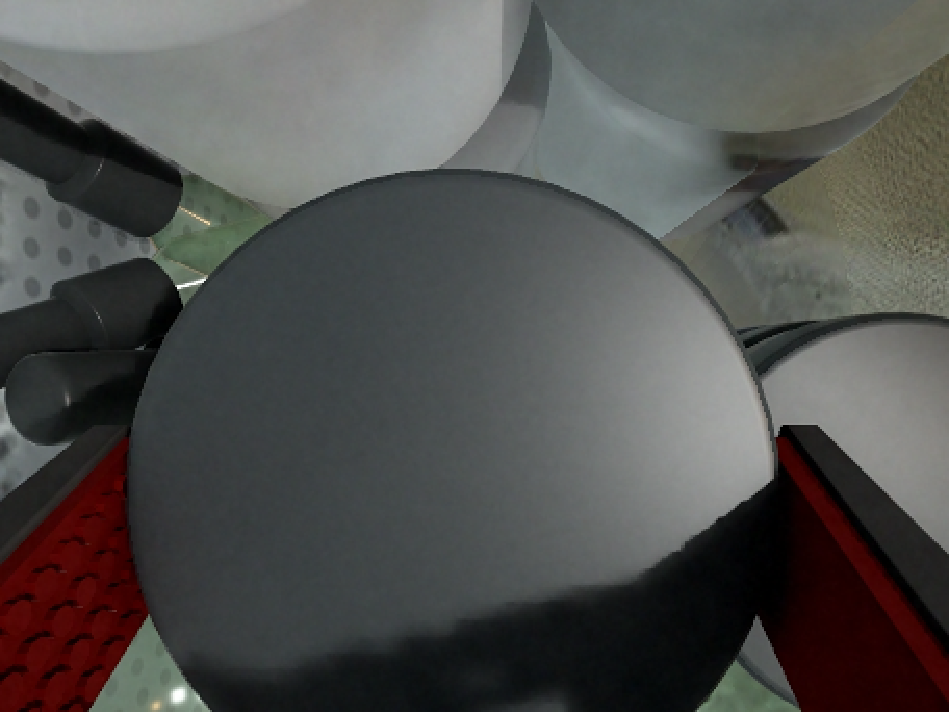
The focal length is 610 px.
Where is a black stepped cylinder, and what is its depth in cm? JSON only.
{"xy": [121, 169], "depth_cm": 13.9}
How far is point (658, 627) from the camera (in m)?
0.072
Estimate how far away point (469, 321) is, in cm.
7.1
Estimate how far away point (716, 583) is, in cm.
7.2
